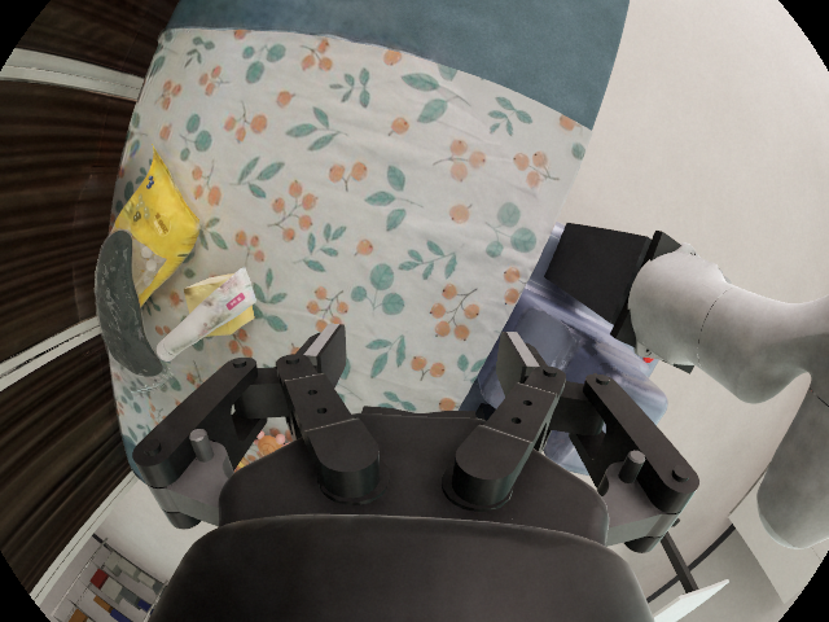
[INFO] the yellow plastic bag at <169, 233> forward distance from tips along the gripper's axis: 0.238 metres
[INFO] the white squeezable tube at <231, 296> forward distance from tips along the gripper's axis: 0.194 metres
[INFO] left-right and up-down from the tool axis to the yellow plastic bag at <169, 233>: left: 0.369 metres, then up: 0.053 metres
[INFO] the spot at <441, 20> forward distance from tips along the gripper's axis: 0.273 metres
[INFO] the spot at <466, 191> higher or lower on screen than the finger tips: higher
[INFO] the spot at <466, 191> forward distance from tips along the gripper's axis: 0.270 metres
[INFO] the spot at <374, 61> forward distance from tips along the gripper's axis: 0.272 metres
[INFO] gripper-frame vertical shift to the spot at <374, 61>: up: 0.261 metres
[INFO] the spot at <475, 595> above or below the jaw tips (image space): below
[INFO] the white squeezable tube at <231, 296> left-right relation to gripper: left
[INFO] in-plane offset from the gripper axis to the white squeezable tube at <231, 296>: left: 0.232 metres, then down: 0.029 metres
